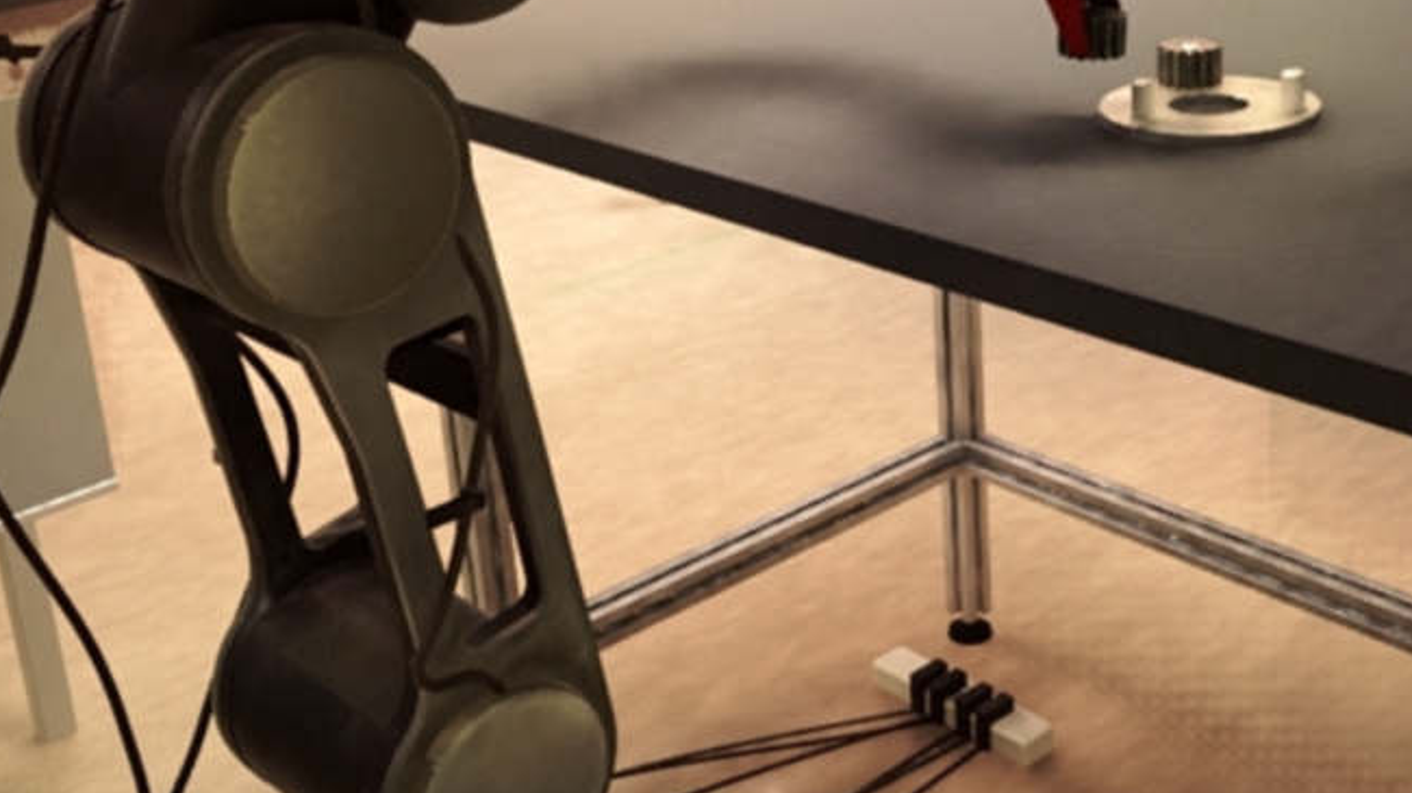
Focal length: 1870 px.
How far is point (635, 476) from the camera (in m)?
2.765
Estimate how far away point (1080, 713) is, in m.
2.119
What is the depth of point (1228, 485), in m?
2.610
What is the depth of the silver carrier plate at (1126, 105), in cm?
116.8
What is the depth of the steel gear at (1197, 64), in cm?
118.0
